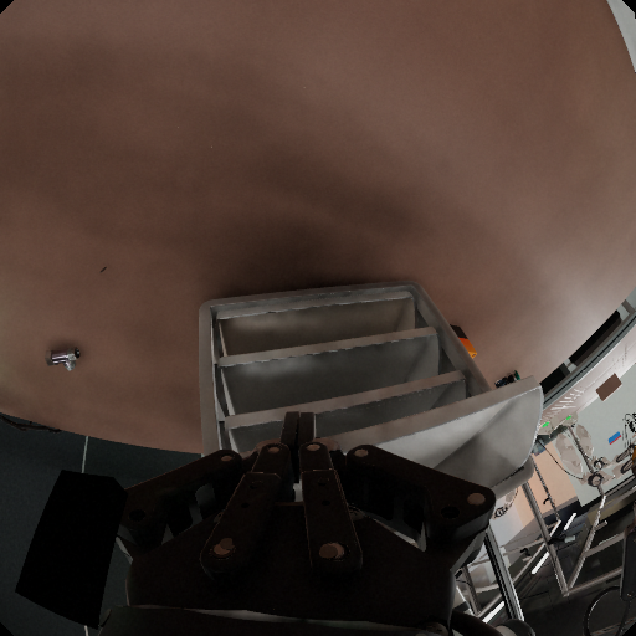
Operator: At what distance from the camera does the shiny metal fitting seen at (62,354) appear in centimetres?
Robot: 33.1
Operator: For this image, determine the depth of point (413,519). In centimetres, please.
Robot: 8.8
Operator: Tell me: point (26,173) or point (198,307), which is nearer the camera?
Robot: point (26,173)
